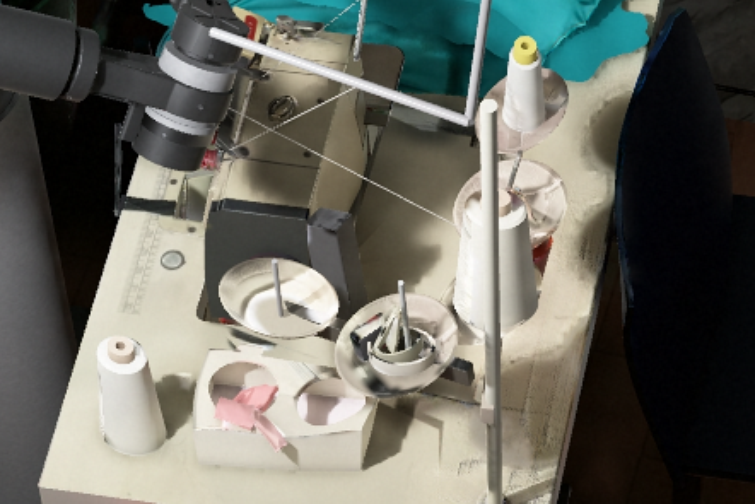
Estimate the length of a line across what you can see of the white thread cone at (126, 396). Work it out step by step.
True size ≈ 6.2 cm
Edges: (99, 397), (156, 395)
Size in pixels = √((156 - 99)² + (397 - 395)²) = 57 px
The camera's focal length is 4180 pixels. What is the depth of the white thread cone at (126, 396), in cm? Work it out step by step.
Depth = focal length · true size / size in pixels = 4180 · 6.2 / 57 = 454.7 cm
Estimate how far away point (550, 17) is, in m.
4.842
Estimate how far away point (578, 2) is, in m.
4.846
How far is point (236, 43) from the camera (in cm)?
402.1
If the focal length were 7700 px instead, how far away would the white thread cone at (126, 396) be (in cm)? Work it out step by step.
Depth = focal length · true size / size in pixels = 7700 · 6.2 / 57 = 837.5 cm
